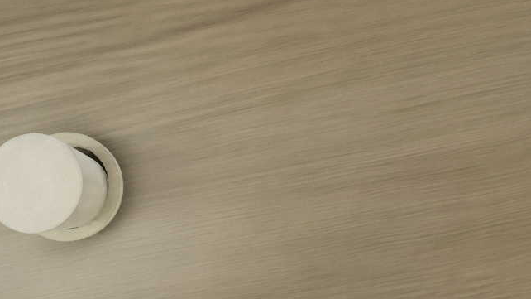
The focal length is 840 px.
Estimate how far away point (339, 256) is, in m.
0.336
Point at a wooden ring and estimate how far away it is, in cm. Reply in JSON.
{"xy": [71, 234], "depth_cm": 31.9}
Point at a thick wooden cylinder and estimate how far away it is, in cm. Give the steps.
Location: (73, 187)
Edges: (19, 231), (68, 145)
Apparent span = √((68 − 19)² + (231 − 145)²) = 99 px
Physical span ≈ 2.9 cm
Distance from the camera = focal length × physical span ÷ apparent span = 840 × 2.9 ÷ 99 = 24.6 cm
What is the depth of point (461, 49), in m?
0.347
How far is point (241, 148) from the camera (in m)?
0.341
